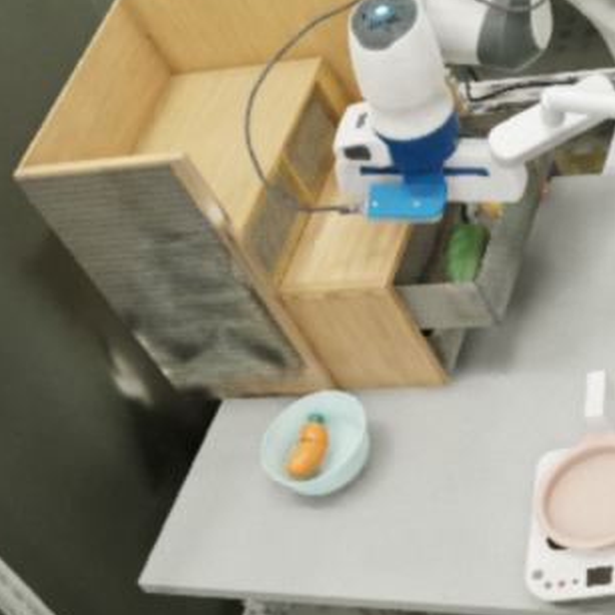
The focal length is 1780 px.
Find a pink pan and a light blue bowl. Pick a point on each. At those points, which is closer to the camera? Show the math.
Pink pan: at (609, 467), depth ≈ 180.8 cm
Light blue bowl: at (353, 419), depth ≈ 202.1 cm
Depths: 180.8 < 202.1
Closer: pink pan
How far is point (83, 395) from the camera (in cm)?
215.2
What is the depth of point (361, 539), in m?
1.92
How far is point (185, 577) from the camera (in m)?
1.98
